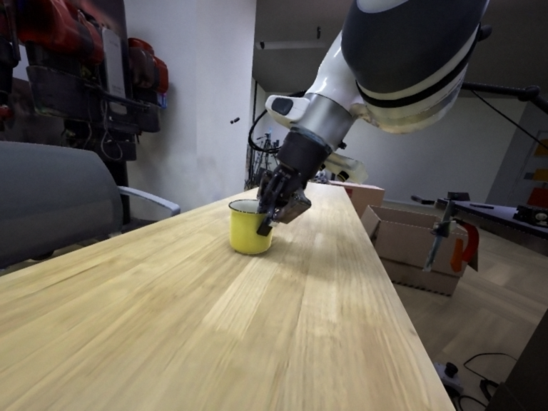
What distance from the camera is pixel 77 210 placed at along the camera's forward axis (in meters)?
0.655

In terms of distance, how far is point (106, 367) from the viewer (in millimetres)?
154

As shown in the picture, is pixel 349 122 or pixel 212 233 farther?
pixel 212 233

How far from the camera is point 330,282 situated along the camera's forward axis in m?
0.294

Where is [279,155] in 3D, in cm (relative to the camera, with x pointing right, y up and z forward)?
(0.8, 7.7, 28.7)

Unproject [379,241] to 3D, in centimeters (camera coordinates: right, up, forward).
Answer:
(80.9, -27.7, 140.9)

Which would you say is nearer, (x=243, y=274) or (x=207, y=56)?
(x=243, y=274)

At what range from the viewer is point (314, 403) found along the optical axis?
146 millimetres

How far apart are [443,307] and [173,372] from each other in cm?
175.5

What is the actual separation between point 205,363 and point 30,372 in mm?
134

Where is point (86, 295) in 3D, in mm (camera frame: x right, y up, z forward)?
(-227, -108, 222)

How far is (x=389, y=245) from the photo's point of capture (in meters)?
1.393

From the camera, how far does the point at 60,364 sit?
0.502 feet

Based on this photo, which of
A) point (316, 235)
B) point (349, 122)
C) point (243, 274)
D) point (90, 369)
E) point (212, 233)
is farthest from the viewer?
point (316, 235)

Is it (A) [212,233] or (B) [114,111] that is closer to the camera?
(A) [212,233]

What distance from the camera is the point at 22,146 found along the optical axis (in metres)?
0.563

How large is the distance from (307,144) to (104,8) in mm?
1557

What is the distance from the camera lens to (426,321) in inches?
44.37

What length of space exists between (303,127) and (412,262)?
1.591 m

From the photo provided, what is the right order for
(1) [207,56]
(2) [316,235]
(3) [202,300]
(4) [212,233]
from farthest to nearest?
(1) [207,56] → (2) [316,235] → (4) [212,233] → (3) [202,300]

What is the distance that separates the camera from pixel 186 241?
37.2cm

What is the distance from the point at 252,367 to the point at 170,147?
1.792 metres

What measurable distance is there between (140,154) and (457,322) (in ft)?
8.881
